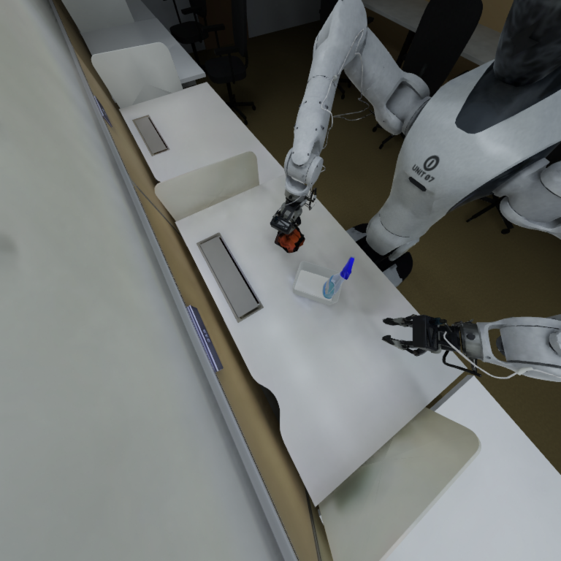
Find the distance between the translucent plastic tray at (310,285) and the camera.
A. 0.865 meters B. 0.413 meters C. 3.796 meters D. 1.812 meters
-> A
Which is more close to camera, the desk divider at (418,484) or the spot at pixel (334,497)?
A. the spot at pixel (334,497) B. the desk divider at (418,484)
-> B
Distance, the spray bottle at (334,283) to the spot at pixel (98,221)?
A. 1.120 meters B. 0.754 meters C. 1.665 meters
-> B
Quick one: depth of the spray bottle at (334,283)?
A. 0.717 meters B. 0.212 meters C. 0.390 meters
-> A
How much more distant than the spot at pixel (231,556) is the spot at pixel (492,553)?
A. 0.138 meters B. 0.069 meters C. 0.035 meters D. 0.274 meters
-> D
